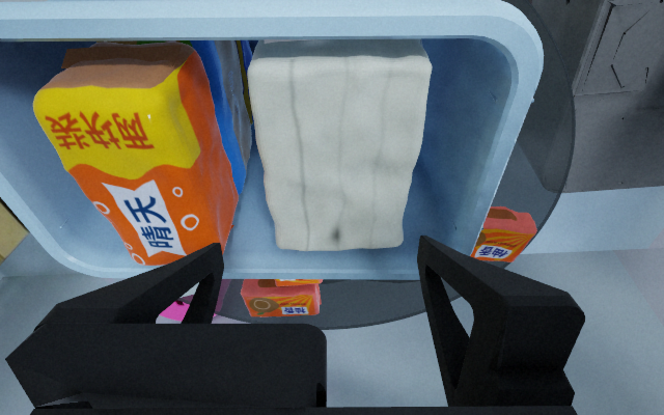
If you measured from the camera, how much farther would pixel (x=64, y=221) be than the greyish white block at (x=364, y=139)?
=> 2.5 inches
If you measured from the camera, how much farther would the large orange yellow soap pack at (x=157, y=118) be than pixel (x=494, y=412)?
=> 3.9 inches
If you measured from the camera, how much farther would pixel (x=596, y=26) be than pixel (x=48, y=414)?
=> 15.3 inches
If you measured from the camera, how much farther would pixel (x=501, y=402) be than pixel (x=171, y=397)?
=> 0.9 inches
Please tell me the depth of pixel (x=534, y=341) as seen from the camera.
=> 3.8 inches
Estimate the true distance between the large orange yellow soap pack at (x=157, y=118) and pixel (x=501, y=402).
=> 6.6 inches
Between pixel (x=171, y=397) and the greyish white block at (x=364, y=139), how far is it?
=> 5.8 inches
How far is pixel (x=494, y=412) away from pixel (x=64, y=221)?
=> 11.2 inches
